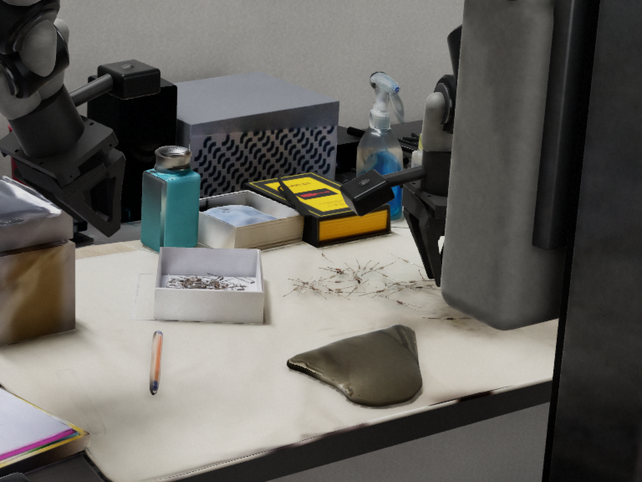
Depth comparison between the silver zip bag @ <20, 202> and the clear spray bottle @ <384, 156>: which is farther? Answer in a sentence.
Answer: The clear spray bottle, it's more distant.
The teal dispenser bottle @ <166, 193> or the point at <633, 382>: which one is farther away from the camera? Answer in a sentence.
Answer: The teal dispenser bottle @ <166, 193>, it's more distant.
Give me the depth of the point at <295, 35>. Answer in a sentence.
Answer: It's 2.65 m away.
